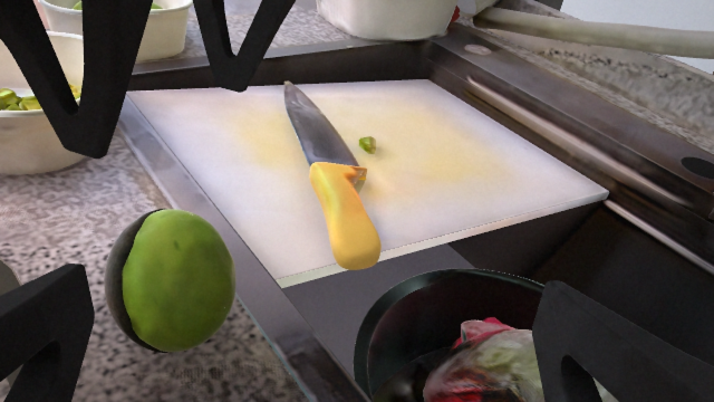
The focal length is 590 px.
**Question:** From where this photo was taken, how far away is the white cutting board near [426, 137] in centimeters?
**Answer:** 56.5 cm

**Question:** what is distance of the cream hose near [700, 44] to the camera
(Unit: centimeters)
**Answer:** 52.8 cm

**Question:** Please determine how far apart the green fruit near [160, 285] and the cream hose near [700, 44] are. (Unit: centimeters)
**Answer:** 51.0 cm

